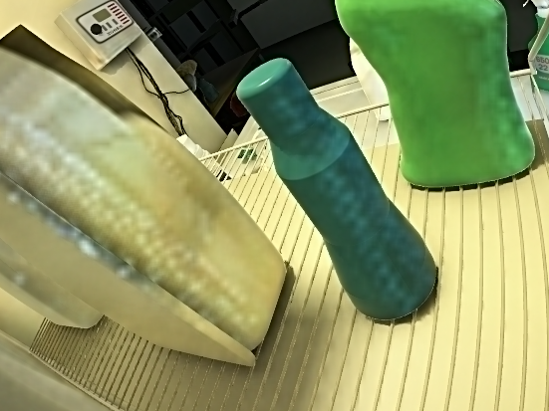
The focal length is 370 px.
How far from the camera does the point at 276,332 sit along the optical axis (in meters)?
0.240

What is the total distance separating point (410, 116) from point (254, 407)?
20.6 cm

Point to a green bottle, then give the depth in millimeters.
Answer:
[422, 20], 161 millimeters

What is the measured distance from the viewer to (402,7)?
0.160 metres

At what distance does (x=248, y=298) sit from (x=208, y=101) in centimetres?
171.3

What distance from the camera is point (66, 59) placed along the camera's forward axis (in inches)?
6.56

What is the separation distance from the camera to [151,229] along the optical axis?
0.171 meters

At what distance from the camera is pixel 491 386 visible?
0.143 metres

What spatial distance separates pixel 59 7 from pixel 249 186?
87.7 centimetres

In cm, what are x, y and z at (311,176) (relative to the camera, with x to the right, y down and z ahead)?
(1.4, -1.1, 14.1)

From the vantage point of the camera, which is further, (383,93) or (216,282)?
(383,93)

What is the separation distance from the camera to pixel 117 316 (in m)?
0.237

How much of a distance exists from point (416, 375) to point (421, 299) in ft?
0.142

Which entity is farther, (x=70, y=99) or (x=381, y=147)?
(x=381, y=147)

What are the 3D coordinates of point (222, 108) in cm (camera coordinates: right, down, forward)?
(-33.3, -62.3, 229.1)

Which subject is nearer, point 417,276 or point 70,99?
point 70,99

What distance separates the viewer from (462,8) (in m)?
0.149

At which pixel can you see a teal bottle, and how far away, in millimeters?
[339, 210], 152 millimeters

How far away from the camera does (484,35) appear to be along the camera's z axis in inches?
6.09

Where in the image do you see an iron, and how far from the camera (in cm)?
[183, 247], 18.4 cm
